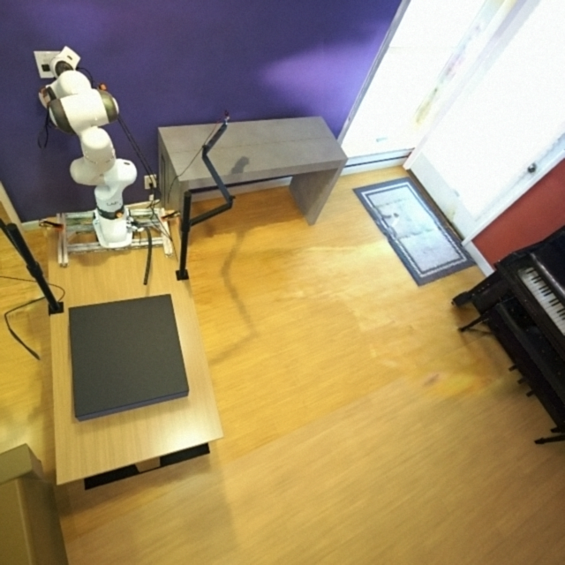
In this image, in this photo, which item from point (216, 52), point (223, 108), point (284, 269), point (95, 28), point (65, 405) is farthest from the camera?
point (284, 269)

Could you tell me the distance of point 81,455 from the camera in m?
1.436

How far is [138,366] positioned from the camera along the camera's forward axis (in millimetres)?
1562

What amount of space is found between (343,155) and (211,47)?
1083 millimetres

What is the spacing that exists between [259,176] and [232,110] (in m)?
0.485

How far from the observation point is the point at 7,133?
1.995 m

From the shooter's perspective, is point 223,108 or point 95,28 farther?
point 223,108

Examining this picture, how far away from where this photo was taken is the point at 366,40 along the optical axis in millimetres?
2491

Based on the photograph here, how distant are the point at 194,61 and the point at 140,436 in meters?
1.920

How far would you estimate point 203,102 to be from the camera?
2.355 meters

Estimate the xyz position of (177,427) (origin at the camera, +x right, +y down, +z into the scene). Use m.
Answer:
(-0.432, 0.595, 1.568)

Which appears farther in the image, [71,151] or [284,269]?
[284,269]

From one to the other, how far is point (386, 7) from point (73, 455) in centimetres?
287.5

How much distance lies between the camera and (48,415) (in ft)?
6.903

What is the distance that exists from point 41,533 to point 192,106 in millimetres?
2253

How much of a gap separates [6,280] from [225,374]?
1498 millimetres

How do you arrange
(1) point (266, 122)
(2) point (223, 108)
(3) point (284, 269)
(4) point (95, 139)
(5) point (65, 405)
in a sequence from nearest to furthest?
(4) point (95, 139) → (5) point (65, 405) → (2) point (223, 108) → (1) point (266, 122) → (3) point (284, 269)

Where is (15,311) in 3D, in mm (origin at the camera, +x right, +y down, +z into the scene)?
(-1625, 175, 2329)

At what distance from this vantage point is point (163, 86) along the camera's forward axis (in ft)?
7.064

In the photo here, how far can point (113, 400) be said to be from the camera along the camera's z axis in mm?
1476

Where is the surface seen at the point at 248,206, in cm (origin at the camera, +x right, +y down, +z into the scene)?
(-28.6, -64.2, 322.0)

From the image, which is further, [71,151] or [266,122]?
[266,122]

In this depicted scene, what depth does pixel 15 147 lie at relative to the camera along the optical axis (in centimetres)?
207.8
